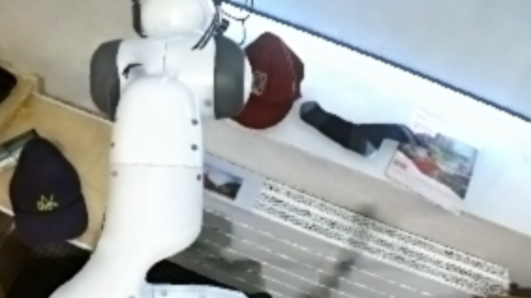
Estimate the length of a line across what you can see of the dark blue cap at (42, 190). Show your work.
Real size ~ 17.0 cm
Edges: (9, 198), (80, 182)
Size in the image = sqrt((80 - 9)**2 + (198 - 182)**2) = 73 px
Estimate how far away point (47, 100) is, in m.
1.425
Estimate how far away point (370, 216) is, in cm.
138.4
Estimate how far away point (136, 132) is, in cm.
59.2
